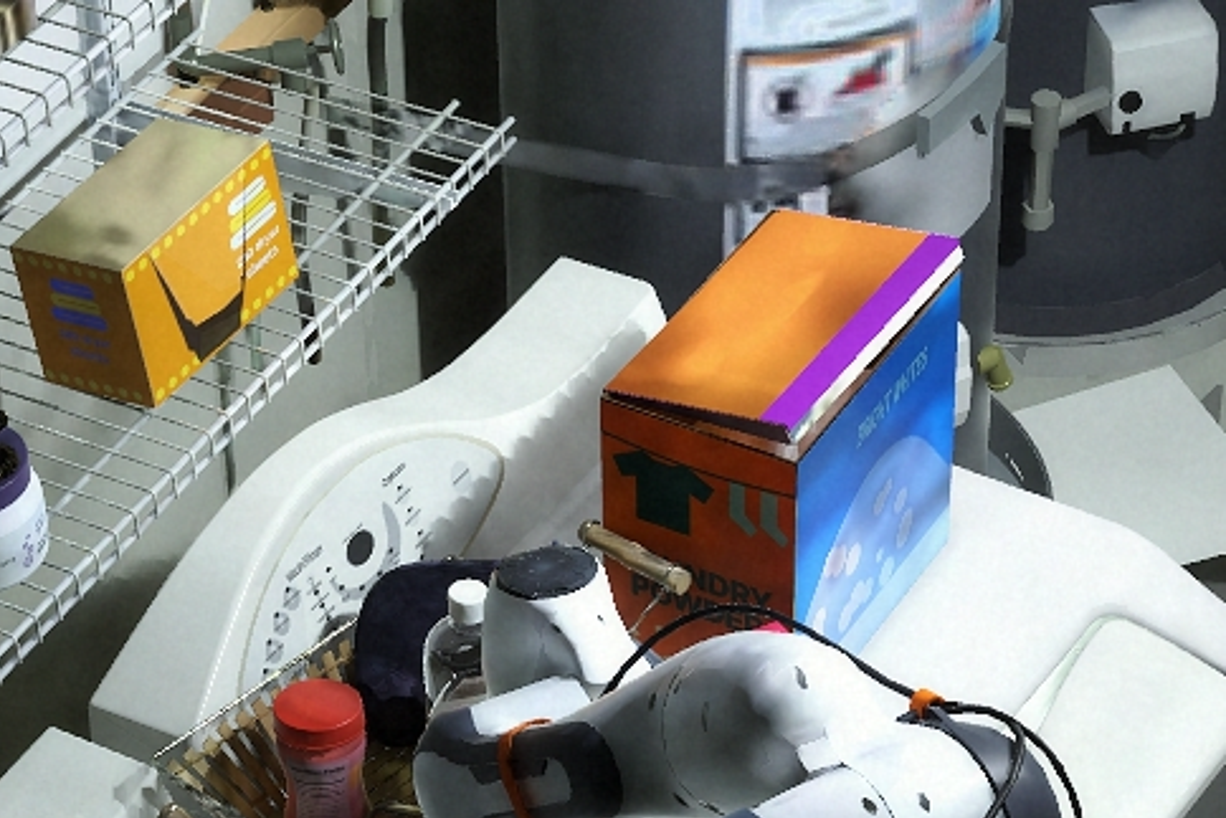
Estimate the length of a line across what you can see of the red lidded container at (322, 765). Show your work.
True size ≈ 5.7 cm
Edges: (284, 770), (361, 762)
Apparent size = sqrt((361 - 284)^2 + (770 - 762)^2) = 77 px
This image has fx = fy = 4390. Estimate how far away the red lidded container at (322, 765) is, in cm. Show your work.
Distance from the camera = focal length * true size / apparent size = 4390 * 5.7 / 77 = 325.0 cm
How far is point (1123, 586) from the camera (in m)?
3.504
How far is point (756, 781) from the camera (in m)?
2.472
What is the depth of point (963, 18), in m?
3.766
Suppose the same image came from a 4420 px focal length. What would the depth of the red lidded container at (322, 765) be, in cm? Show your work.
Distance from the camera = focal length * true size / apparent size = 4420 * 5.7 / 77 = 327.2 cm
